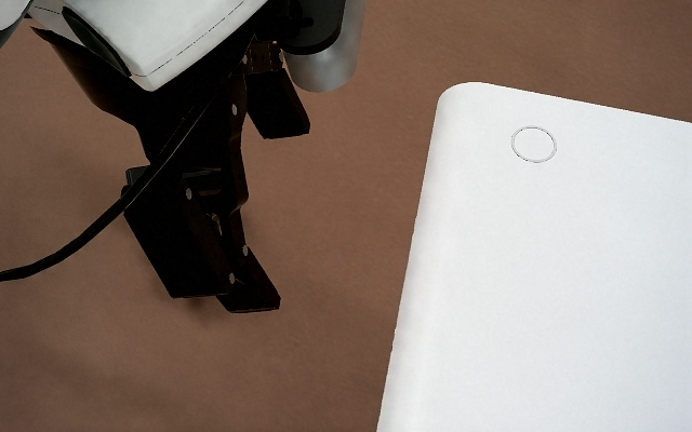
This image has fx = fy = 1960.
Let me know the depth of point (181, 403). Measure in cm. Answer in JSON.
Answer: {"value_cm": 89.0}
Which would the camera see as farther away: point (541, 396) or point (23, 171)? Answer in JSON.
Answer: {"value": "point (23, 171)"}
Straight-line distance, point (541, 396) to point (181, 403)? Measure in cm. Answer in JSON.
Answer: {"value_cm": 35.8}
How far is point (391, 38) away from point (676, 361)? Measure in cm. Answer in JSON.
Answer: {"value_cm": 48.0}
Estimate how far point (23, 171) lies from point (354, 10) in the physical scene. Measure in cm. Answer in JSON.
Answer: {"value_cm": 30.8}
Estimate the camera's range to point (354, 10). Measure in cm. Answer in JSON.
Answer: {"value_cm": 70.4}
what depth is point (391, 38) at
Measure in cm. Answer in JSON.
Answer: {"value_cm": 102.4}
